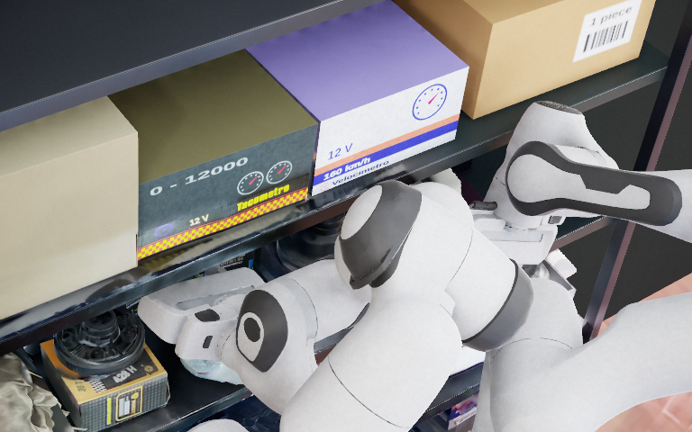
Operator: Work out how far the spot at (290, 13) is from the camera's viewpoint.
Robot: 1.57 m.
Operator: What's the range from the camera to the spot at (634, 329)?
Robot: 1.53 m.
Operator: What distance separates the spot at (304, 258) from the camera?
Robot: 2.04 m.
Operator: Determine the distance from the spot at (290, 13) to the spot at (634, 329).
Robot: 0.53 m.
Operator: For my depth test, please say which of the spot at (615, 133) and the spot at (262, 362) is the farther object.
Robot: The spot at (615, 133).
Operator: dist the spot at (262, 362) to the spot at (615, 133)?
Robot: 1.61 m.
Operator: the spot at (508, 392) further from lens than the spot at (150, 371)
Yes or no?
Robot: No.
